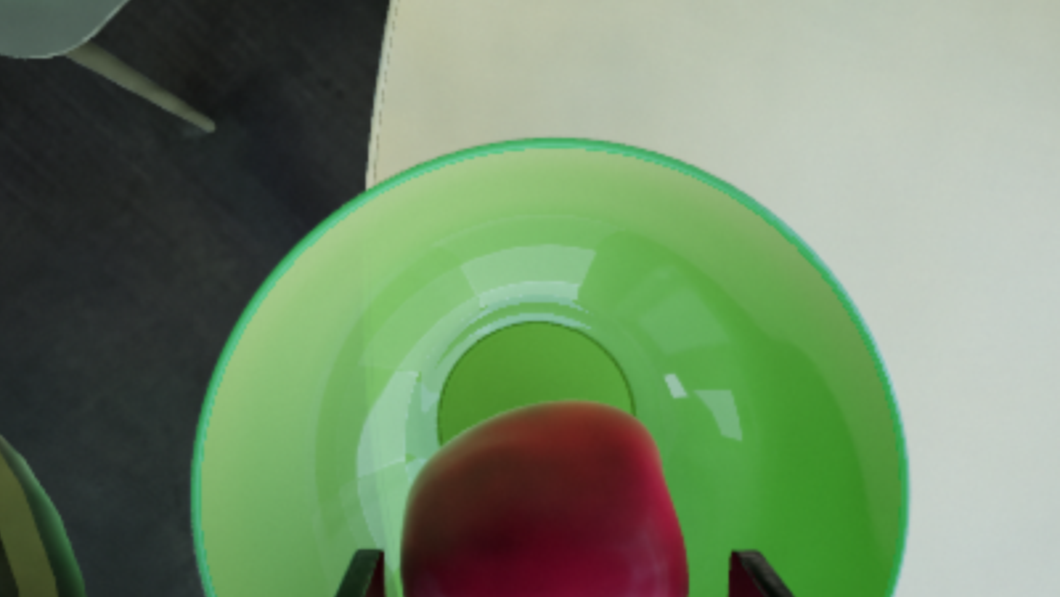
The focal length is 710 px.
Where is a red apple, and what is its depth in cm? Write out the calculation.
Pixel: (499, 577)
Opposite edges: (400, 546), (686, 546)
Size in pixels = 686 − 400 = 286 px
True size ≈ 6.8 cm
Depth = focal length × true size / size in pixels = 710 × 6.8 / 286 = 16.9 cm
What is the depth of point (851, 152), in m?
0.216
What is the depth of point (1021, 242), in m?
0.220
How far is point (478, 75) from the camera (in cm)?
21.3
